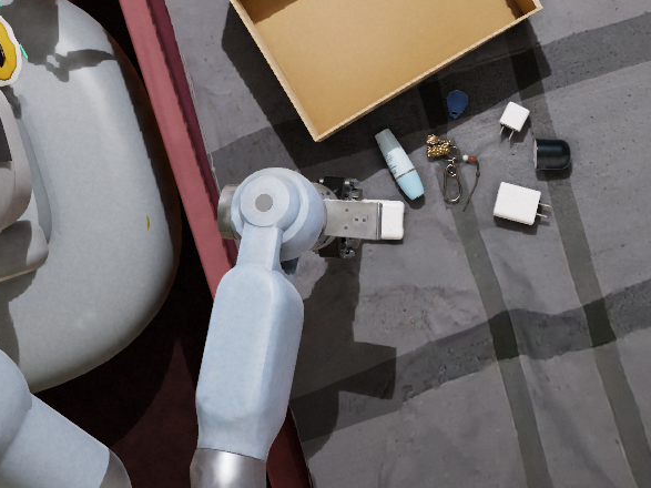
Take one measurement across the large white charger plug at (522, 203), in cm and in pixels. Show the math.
Physical span ~ 4.0 cm
Endpoints: (518, 221), (527, 188)
Apparent span = sqrt((527 - 518)**2 + (221 - 188)**2) = 34 px
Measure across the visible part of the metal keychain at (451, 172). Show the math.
Physical span ~ 7.6 cm
Endpoints: (436, 136), (461, 195)
Apparent span = sqrt((461 - 436)**2 + (195 - 136)**2) = 64 px
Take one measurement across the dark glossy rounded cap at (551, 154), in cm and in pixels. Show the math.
Physical span ~ 4.4 cm
Endpoints: (533, 154), (570, 154)
Apparent span = 570 - 533 = 37 px
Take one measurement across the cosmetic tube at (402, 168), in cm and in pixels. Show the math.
Physical span ~ 8.8 cm
Endpoints: (381, 131), (418, 196)
Apparent span = sqrt((418 - 381)**2 + (196 - 131)**2) = 75 px
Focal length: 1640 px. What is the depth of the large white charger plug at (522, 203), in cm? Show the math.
Depth = focal length * physical span / apparent span = 1640 * 4.0 / 34 = 192.9 cm
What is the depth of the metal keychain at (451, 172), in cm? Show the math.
Depth = focal length * physical span / apparent span = 1640 * 7.6 / 64 = 194.8 cm
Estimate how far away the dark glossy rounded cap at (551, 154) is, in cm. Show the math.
Depth = focal length * physical span / apparent span = 1640 * 4.4 / 37 = 195.0 cm
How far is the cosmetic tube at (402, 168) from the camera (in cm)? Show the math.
Depth = focal length * physical span / apparent span = 1640 * 8.8 / 75 = 192.4 cm
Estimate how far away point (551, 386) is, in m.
1.92
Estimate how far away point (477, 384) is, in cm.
192.9
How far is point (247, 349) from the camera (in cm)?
160.2
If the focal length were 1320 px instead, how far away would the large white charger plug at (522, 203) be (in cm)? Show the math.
Depth = focal length * physical span / apparent span = 1320 * 4.0 / 34 = 155.3 cm
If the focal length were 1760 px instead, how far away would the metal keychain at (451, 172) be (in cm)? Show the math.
Depth = focal length * physical span / apparent span = 1760 * 7.6 / 64 = 209.0 cm
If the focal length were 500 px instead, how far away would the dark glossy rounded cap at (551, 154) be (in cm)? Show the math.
Depth = focal length * physical span / apparent span = 500 * 4.4 / 37 = 59.5 cm
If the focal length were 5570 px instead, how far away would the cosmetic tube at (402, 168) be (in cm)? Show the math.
Depth = focal length * physical span / apparent span = 5570 * 8.8 / 75 = 653.5 cm
